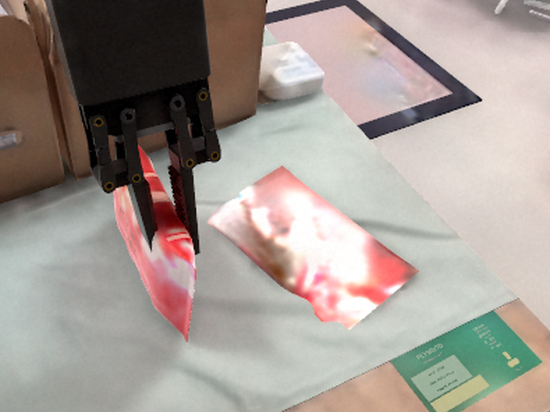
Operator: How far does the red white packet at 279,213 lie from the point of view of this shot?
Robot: 24.1 inches or so.
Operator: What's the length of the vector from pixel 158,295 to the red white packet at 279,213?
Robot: Around 6.7 inches.
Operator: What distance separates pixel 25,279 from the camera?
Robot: Maybe 21.2 inches.
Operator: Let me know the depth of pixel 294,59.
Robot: That's 30.4 inches.
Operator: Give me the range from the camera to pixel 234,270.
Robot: Looks like 22.3 inches.
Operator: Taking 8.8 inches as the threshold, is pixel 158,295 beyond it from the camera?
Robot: yes
